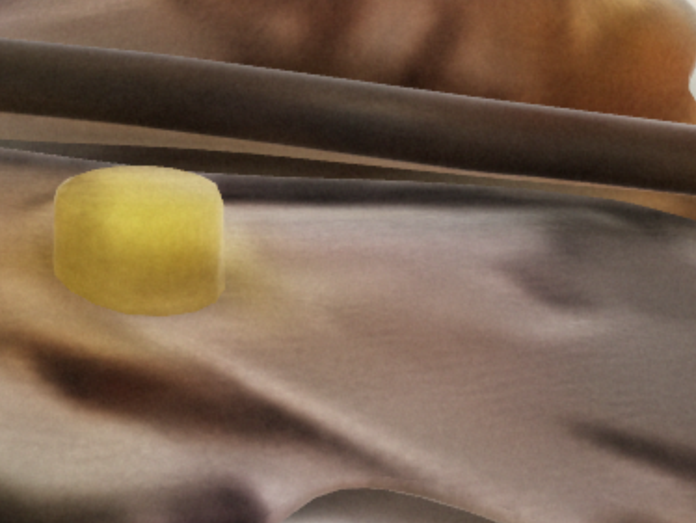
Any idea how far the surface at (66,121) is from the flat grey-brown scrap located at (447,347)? 13.4 centimeters
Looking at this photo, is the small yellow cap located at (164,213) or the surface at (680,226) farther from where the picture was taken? the surface at (680,226)
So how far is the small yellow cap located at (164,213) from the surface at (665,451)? 7.0 centimeters
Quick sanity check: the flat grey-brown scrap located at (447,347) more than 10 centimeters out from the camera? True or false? true
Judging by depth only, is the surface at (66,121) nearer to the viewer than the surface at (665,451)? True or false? false
